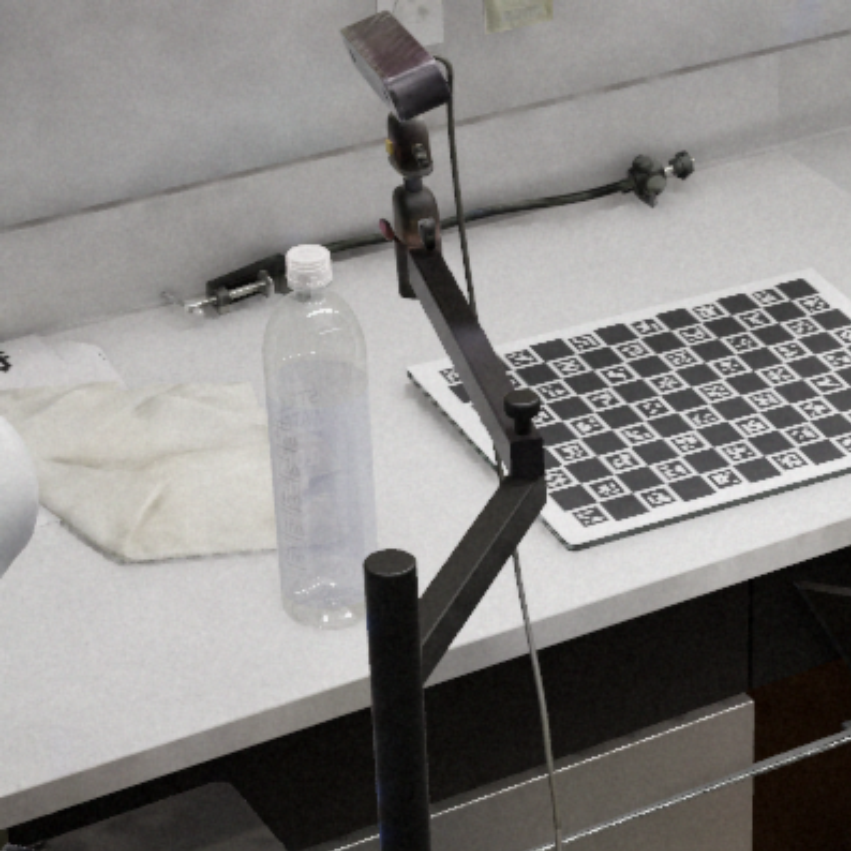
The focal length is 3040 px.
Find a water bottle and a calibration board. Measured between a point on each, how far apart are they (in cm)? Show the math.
Water bottle: at (324, 524), depth ≈ 217.5 cm
Calibration board: at (693, 378), depth ≈ 254.5 cm
Difference in the image plane ≈ 27.6 cm
Depth difference = 254.5 - 217.5 = 37.0 cm
Straight-line distance = √(difference in the image plane² + depth difference²) = √(27.6² + 37.0²) = 46.2 cm
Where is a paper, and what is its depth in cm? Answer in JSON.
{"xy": [65, 361], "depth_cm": 257.1}
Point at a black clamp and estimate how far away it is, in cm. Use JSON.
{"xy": [646, 170], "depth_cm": 285.6}
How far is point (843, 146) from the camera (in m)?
3.000
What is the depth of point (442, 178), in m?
2.785
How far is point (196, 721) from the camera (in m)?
2.128
